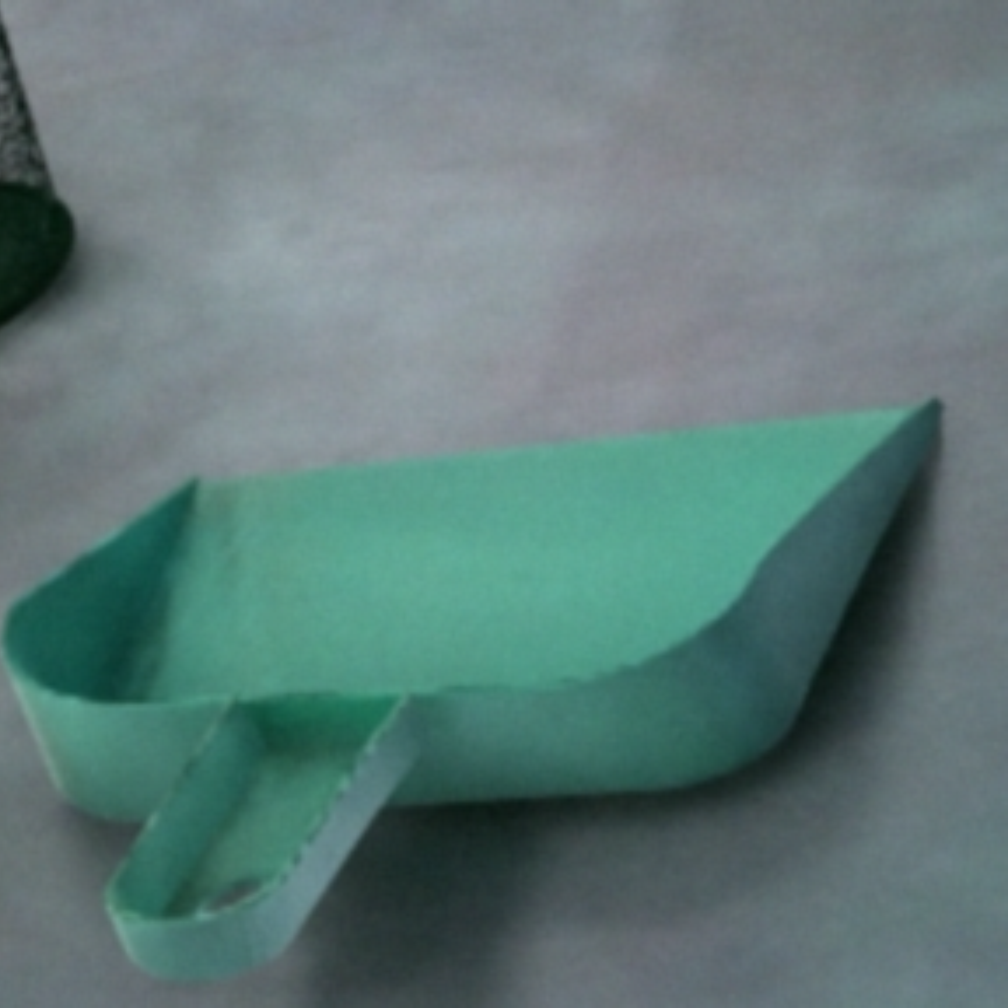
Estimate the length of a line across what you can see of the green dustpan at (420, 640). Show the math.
Actual size ≈ 16.5 cm
Opposite edges: (59, 789), (934, 430)
Size in pixels = √((934 − 59)² + (789 − 430)²) = 946 px
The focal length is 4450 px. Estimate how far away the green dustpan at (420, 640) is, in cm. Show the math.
Distance = focal length × actual size / size in pixels = 4450 × 16.5 / 946 = 77.6 cm
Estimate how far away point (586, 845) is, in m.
0.705
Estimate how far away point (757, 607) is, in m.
0.701
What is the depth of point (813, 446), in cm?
78.6
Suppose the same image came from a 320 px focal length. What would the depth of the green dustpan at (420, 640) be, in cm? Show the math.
Distance = focal length × actual size / size in pixels = 320 × 16.5 / 946 = 5.6 cm
